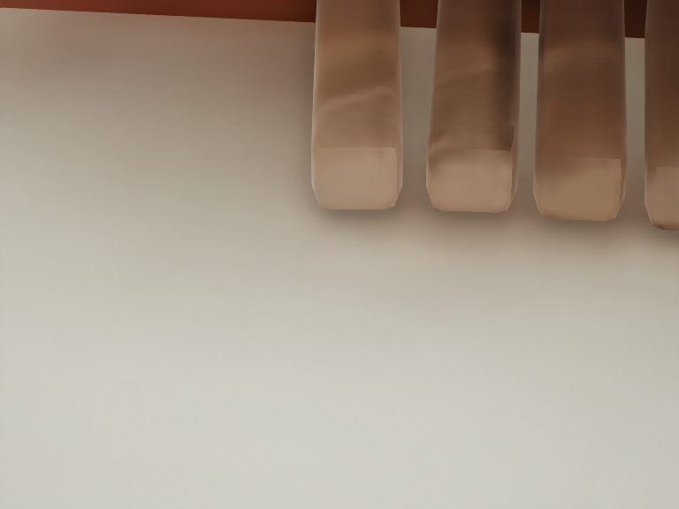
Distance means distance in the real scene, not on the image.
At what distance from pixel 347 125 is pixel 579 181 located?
0.048 m

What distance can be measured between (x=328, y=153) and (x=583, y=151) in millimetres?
51

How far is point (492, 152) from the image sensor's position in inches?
18.44

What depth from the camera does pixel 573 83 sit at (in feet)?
1.595

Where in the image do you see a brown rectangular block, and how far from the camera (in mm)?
(353,108), 479 mm

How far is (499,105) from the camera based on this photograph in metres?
0.480

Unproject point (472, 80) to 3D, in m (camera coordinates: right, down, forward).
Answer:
(0.028, -0.036, 0.487)

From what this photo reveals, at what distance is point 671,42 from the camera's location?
498mm

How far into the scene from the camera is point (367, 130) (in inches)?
18.59

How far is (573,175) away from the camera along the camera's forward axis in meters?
0.467

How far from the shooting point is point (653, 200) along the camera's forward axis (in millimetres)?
467

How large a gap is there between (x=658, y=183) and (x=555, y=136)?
23 mm

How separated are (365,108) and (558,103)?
0.039 m

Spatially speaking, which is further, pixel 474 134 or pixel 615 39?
pixel 615 39

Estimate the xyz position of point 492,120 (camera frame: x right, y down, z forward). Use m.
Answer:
(0.031, -0.027, 0.475)

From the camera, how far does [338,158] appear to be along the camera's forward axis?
0.470 meters
